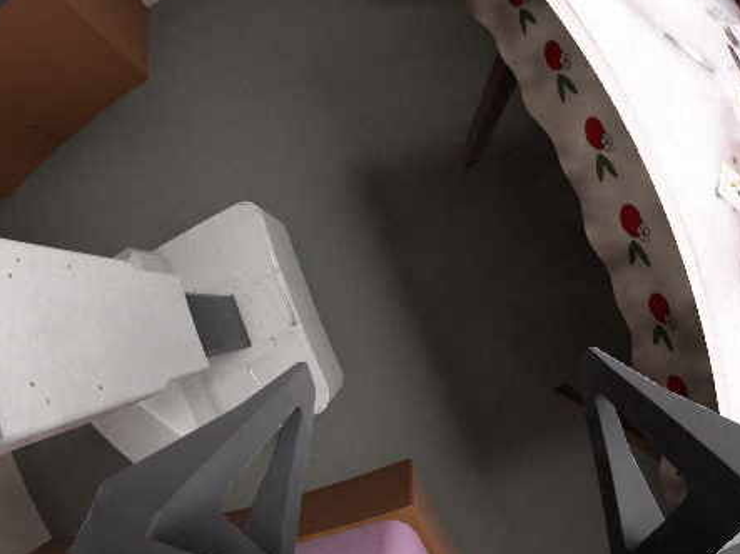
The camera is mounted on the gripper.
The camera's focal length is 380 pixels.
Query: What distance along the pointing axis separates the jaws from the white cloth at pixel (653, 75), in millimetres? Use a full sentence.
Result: Projected onto the approach axis, the distance from the fingertips to the white cloth at pixel (653, 75) comes to 321 millimetres.
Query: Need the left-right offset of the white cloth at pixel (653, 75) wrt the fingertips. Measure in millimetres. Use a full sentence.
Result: The left/right displacement of the white cloth at pixel (653, 75) relative to the tool tip is 247 millimetres right.
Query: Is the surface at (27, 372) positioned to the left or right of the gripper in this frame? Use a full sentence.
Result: To center on the surface at (27, 372), the arm must translate left.
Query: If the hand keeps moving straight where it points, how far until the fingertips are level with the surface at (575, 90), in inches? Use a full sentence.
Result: Looking down the gripper's axis, the fingertips are behind the surface at (575, 90) by 13.8 inches.
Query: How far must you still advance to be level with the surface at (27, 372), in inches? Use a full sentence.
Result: In the gripper's forward direction, the gap from the tips to the surface at (27, 372) measures 1.3 inches.
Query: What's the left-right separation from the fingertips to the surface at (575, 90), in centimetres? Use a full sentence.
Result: The sideways correction needed to align the end effector with the surface at (575, 90) is 16.1 centimetres right.
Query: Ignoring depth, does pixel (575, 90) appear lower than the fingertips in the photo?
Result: No.
